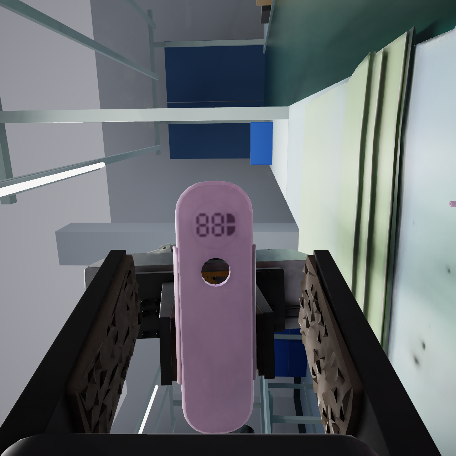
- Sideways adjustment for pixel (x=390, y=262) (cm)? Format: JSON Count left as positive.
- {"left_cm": -14.5}
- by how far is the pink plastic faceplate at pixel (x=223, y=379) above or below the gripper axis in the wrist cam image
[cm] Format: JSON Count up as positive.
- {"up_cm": -4.9}
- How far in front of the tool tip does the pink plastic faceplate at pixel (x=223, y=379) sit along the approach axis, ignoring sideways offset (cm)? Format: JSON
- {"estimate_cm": 0.9}
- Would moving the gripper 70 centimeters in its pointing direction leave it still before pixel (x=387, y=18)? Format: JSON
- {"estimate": false}
